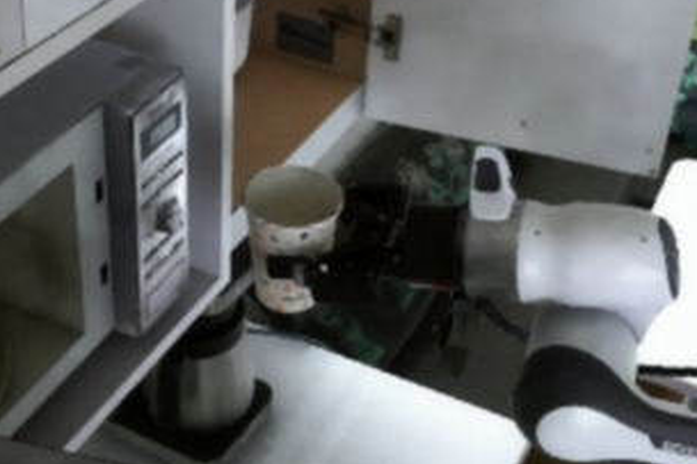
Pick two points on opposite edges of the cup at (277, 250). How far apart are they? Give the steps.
Physical size ≈ 12.7 cm
Edge pixels: (264, 303), (300, 167)
Size in pixels = √((300 - 264)² + (303 - 167)²) = 141 px
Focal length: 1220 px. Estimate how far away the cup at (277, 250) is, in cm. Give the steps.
Depth = focal length × physical size / size in pixels = 1220 × 12.7 / 141 = 109.9 cm
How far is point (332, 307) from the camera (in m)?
2.307
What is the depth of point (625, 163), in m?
1.566
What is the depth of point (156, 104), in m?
1.075
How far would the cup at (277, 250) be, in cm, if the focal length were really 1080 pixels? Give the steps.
Depth = focal length × physical size / size in pixels = 1080 × 12.7 / 141 = 97.3 cm
